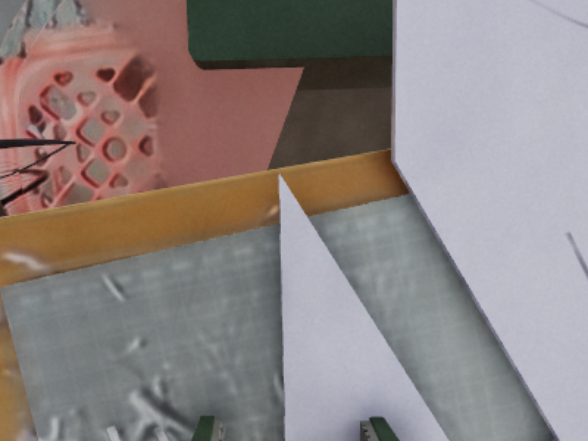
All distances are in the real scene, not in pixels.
the spot at 553,288–the spot at 306,71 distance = 48.6 cm.
the spot at 271,8 z-depth = 55.8 cm.
distance camera to the spot at 553,288 = 20.1 cm.
